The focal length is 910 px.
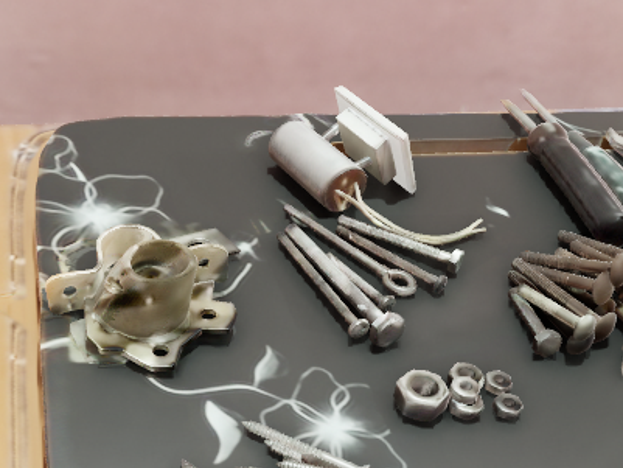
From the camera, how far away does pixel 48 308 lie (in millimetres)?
380

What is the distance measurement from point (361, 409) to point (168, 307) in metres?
0.087

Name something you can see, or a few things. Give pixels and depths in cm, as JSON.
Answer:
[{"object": "capacitor", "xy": [325, 168], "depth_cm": 46.3}, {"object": "big bolt", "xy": [379, 330], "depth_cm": 38.4}, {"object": "brass metal bracket", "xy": [165, 272], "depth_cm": 37.6}, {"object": "black screwdriver", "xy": [584, 196], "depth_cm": 48.6}, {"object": "eye bolt", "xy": [316, 227], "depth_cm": 45.4}]

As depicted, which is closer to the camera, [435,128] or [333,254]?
[333,254]

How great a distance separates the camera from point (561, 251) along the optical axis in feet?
1.480

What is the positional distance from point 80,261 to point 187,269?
77mm

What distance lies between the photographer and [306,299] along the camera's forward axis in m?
0.414

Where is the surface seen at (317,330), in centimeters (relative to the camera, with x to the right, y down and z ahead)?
(0.3, 4.2, 39.7)

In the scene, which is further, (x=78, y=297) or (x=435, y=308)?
(x=435, y=308)

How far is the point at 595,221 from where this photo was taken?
47.4 centimetres

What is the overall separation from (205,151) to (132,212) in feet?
0.235

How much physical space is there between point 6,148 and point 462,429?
0.307 meters

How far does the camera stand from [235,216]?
0.460 meters

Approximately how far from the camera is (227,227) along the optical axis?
0.452 metres

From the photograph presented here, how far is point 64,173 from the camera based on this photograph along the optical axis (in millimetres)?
468

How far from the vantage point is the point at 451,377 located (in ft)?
1.230

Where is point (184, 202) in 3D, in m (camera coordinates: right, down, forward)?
(-0.065, -0.016, 0.464)

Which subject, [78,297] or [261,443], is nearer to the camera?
[261,443]
